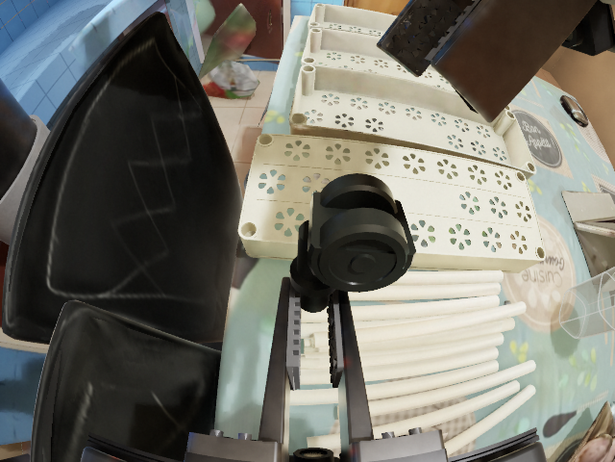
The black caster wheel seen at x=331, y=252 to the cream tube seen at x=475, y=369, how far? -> 10.9 inches
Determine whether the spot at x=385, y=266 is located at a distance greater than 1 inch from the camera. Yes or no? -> Yes
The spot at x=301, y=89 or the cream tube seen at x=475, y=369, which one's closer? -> The cream tube seen at x=475, y=369
